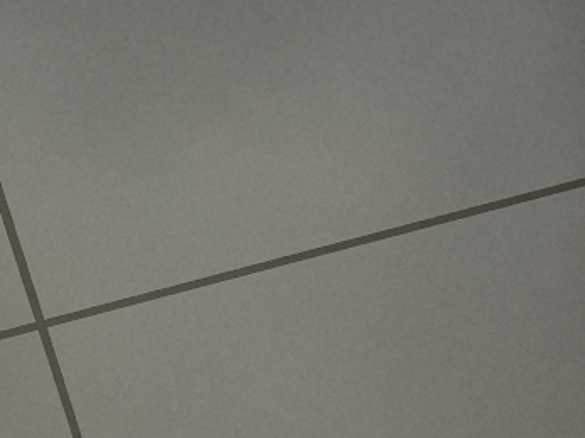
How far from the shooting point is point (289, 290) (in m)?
1.007

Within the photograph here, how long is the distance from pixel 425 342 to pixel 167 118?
24.5cm

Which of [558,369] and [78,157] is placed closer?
[78,157]

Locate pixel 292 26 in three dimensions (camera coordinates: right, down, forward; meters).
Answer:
(0.000, -0.117, 0.929)

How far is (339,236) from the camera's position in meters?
0.997

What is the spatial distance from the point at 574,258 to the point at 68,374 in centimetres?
34.8

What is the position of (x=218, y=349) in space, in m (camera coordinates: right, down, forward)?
(-0.050, 0.087, 1.016)

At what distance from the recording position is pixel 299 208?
982 mm

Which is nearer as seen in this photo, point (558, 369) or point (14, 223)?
point (14, 223)

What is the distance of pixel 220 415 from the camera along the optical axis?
1039 mm

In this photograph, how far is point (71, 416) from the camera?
1.018m

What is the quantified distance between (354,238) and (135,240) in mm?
143

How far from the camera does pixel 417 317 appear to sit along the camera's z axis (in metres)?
1.033

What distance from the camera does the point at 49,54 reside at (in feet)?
2.982

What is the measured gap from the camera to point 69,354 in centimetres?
99.8

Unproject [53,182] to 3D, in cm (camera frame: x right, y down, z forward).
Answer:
(-14.9, -2.3, 94.4)

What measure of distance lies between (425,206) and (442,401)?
153mm

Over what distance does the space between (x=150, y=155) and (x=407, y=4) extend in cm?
18.3

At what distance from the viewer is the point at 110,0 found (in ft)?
2.959

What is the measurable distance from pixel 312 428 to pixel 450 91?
0.845ft
